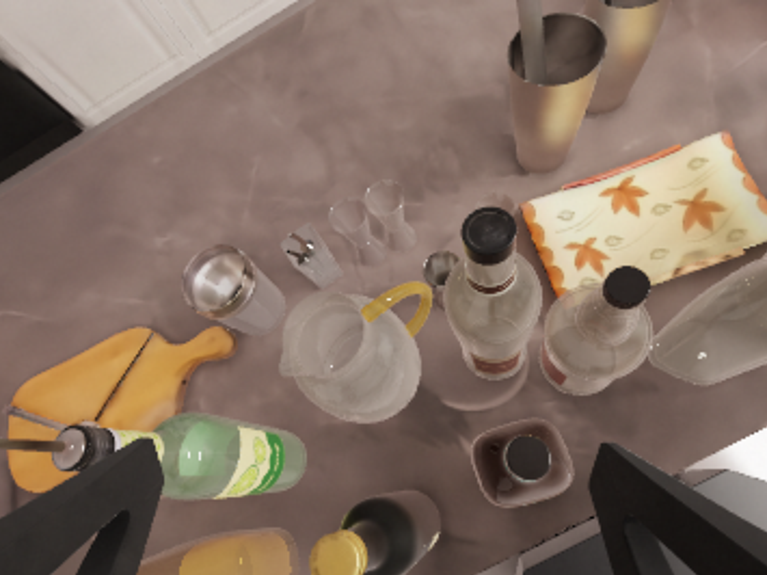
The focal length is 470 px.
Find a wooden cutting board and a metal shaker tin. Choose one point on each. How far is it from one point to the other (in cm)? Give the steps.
Wooden cutting board: pixel (160, 390), depth ≈ 64.1 cm
Metal shaker tin: pixel (584, 46), depth ≈ 49.6 cm
Difference across the image ≈ 64.0 cm
Depth difference = 64.1 - 49.6 = 14.5 cm
Total distance = √(difference across the image² + depth difference²) = √(64.0² + 14.5²) = 65.6 cm
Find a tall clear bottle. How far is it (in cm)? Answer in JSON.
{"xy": [746, 329], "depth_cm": 34.7}
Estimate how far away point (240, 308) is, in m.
0.543
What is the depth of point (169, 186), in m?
0.774
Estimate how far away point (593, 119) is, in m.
0.621
